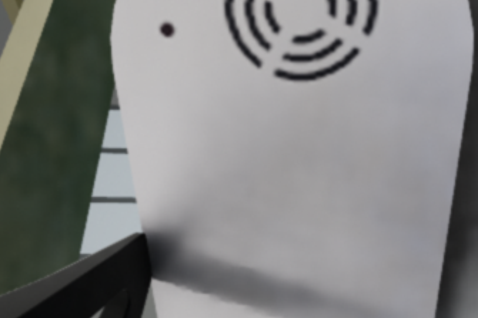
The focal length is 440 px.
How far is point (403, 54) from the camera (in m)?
0.094
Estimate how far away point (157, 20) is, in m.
0.093
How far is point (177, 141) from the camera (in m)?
0.104
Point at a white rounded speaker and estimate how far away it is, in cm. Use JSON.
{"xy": [286, 303], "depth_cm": 12.2}
